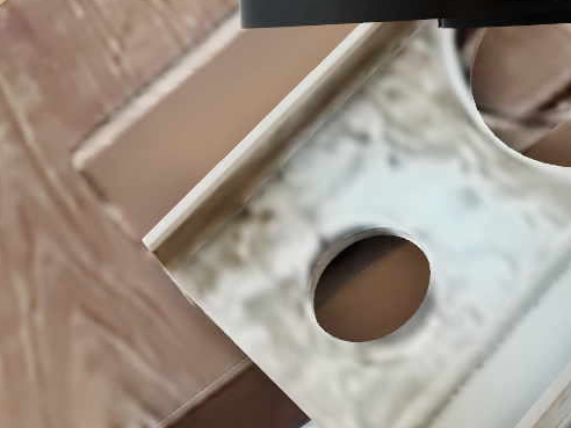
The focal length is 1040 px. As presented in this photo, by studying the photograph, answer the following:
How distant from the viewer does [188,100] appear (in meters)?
0.200

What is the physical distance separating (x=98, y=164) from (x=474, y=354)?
9.0cm

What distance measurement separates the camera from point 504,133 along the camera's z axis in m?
0.167

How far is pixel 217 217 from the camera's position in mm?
153

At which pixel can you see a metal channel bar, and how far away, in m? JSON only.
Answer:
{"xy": [491, 313], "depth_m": 0.145}

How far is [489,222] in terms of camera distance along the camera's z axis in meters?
0.151

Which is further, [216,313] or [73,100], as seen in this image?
[73,100]

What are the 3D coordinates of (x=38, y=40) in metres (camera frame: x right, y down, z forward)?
(-0.054, -0.038, 0.230)

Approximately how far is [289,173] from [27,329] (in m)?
0.060

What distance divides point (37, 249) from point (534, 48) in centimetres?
9.7

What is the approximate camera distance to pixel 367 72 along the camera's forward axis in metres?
0.162

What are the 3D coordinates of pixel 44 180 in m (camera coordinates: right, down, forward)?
(-0.047, -0.007, 0.205)

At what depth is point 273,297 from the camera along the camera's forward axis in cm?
15.0

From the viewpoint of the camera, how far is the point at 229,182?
0.493 ft

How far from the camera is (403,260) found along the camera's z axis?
0.548ft

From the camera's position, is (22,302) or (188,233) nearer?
(188,233)

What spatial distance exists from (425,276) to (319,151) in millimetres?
31

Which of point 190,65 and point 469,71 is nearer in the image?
point 469,71
